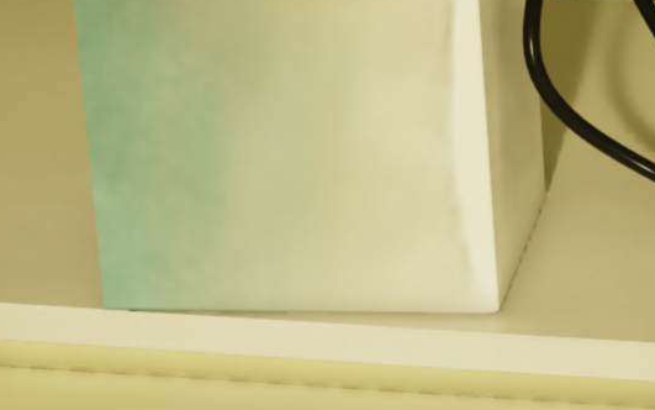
distance camera the box near 362,26
Reply in plain English.
1.37 metres.
Compute the depth of pixel 422,131 in camera coordinates. Reply in plain English.
It's roughly 1.38 metres from the lens.
For this image, determine the depth of pixel 91,329. Reply in plain English.
Its depth is about 1.42 metres.
Which is closer: pixel 3,379, pixel 105,327? Reply in plain English.
Pixel 105,327.
